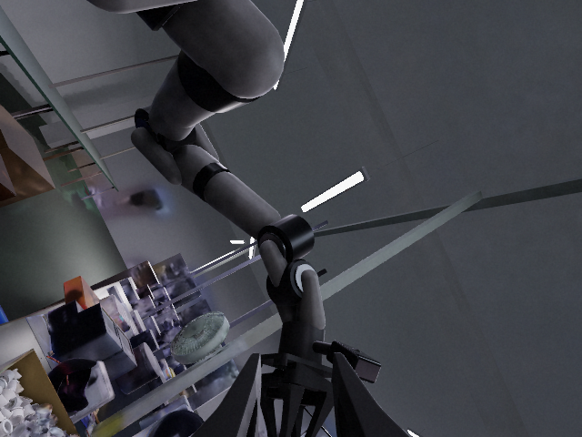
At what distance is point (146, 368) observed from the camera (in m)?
1.406

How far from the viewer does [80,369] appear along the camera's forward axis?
69.2 centimetres

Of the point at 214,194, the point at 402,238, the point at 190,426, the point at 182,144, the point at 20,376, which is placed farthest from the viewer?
the point at 402,238

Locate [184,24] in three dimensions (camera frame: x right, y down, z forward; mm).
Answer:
(-97, -176, 299)

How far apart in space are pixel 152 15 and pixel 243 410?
1.073 feet

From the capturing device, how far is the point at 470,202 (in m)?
1.517

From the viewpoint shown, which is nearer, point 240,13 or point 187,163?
point 240,13

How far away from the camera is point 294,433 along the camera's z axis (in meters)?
0.389

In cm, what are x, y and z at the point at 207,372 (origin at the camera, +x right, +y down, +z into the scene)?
(-26.9, 49.8, 106.4)

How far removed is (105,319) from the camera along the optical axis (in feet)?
3.411

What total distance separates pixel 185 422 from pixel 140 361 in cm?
44.6

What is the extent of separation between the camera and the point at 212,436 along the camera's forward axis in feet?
0.256

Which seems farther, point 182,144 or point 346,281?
point 346,281

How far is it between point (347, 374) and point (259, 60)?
0.967 feet

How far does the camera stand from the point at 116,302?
4.605 ft

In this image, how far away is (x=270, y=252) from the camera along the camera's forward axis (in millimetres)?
430

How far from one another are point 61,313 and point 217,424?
1.201 metres
